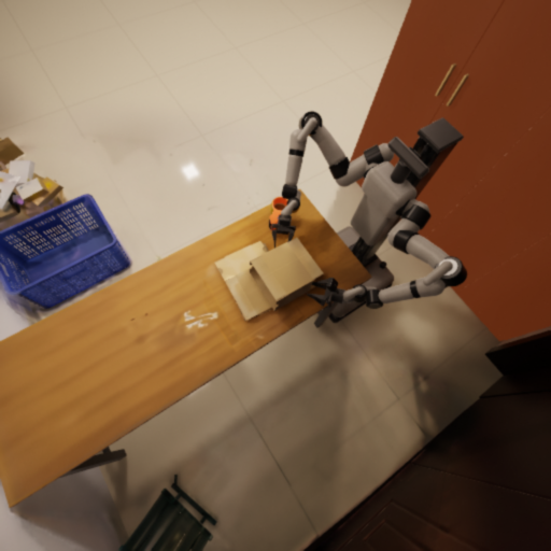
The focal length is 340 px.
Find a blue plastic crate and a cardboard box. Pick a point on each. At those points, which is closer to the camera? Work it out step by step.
Blue plastic crate: pixel (83, 259), depth ≈ 189.7 cm
Cardboard box: pixel (292, 277), depth ≈ 133.9 cm
Comparison: 133.9 < 189.7
Closer to the camera: cardboard box
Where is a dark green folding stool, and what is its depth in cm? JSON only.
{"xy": [167, 536], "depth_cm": 146.6}
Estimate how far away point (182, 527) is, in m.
1.477
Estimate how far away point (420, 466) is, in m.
1.761
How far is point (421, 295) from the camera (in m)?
1.184
